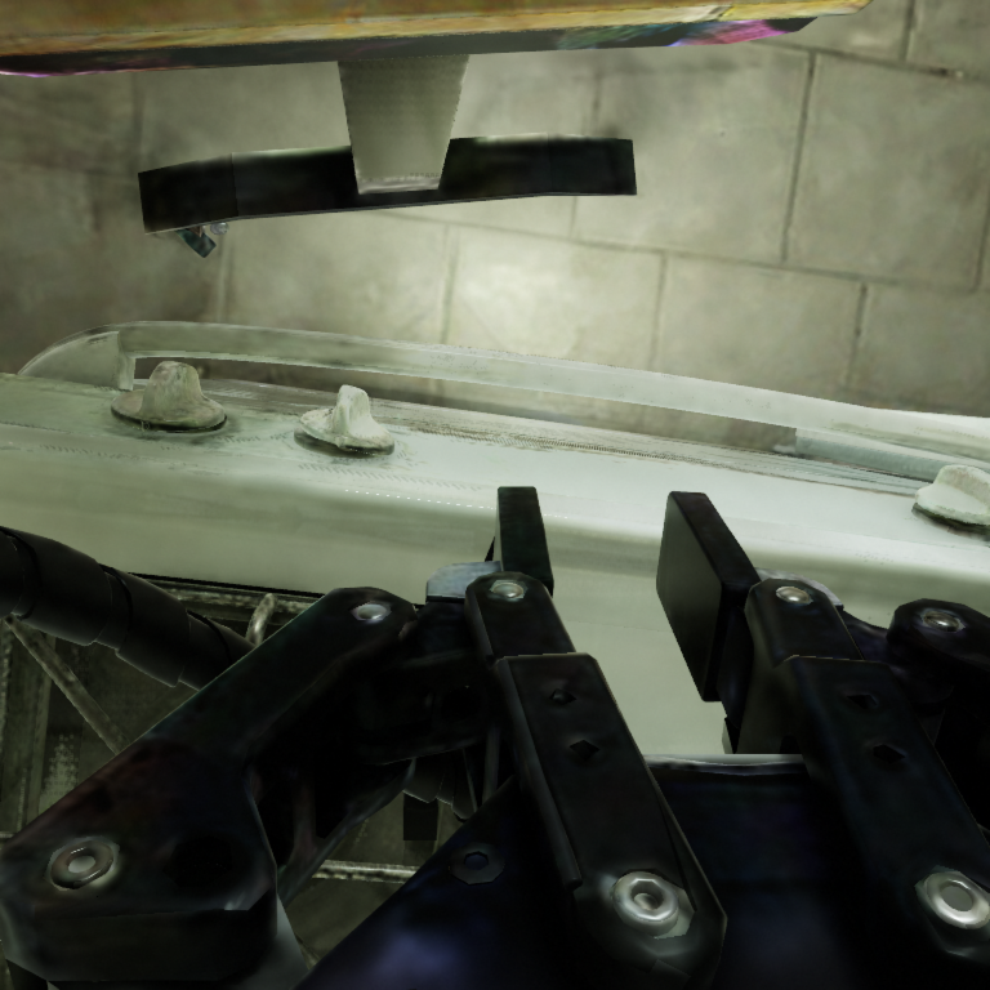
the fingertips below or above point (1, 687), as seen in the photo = above
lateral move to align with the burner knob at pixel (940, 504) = 0.24 m right
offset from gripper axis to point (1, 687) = 0.22 m left; 0.16 m down
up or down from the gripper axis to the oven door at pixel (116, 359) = down
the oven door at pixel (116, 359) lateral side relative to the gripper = left
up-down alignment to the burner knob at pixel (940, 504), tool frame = 0.13 m down
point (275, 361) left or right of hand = left
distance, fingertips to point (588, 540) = 0.24 m
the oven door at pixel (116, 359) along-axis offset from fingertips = 0.35 m
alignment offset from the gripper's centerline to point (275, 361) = 0.13 m left; 0.06 m down
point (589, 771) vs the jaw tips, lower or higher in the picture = lower
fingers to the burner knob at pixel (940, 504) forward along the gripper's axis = 0.29 m
